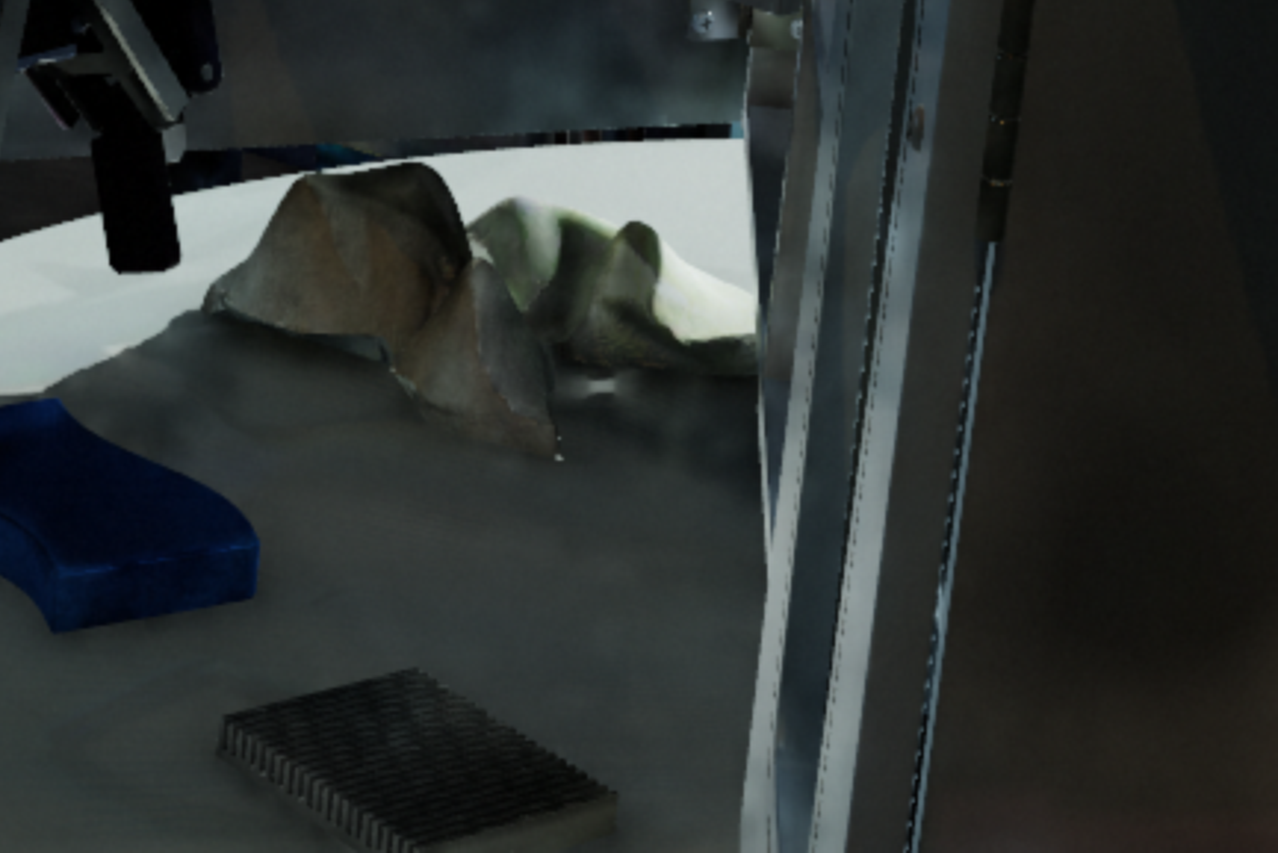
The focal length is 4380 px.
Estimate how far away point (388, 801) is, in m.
1.029
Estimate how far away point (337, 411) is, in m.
1.297
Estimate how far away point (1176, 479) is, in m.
0.623
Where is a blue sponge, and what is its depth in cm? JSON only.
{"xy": [48, 515], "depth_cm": 115.9}
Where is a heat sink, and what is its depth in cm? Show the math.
Position in the image: (396, 742)
Endpoints: (221, 760), (566, 760)
Size in pixels = 566 - 221 = 345 px
Actual size ≈ 8.4 cm
Depth = focal length × actual size / size in pixels = 4380 × 8.4 / 345 = 106.6 cm
